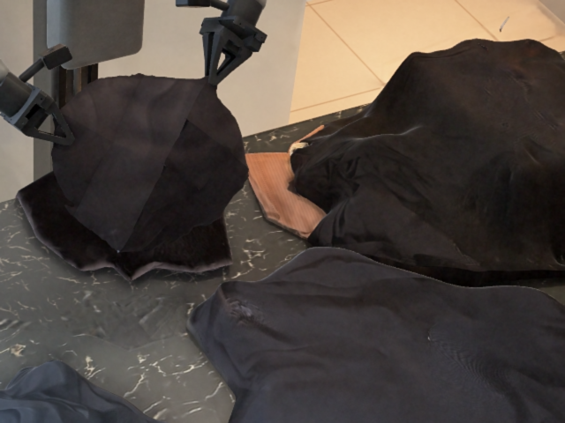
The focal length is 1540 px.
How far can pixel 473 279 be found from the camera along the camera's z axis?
8.471ft

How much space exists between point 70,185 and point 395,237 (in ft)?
1.837

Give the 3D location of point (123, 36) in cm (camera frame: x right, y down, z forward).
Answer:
(-29.7, -32.7, 287.4)

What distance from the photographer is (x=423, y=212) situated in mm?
2589

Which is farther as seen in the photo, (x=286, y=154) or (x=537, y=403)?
(x=286, y=154)

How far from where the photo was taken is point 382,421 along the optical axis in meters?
2.294

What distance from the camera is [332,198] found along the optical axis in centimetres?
267.0

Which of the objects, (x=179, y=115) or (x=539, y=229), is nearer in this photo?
(x=179, y=115)

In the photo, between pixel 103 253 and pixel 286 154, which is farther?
pixel 286 154

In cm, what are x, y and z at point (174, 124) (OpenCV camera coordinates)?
(-16.6, -13.3, 236.3)

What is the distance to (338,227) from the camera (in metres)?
2.598

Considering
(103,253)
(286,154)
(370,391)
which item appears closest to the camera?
(370,391)

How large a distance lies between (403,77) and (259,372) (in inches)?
27.32

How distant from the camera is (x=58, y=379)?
7.435 feet

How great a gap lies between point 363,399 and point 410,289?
261mm

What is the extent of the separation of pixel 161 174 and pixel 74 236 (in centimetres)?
28.5

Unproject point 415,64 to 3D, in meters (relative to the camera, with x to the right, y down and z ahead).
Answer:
(0.238, -0.263, 2.761)

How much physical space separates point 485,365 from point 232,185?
1.604ft

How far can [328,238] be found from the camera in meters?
2.601

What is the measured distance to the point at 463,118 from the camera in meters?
2.664

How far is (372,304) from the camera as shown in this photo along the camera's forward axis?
247.4 centimetres

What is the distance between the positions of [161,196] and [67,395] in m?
0.339

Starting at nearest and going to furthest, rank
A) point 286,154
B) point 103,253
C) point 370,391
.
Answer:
point 370,391, point 103,253, point 286,154
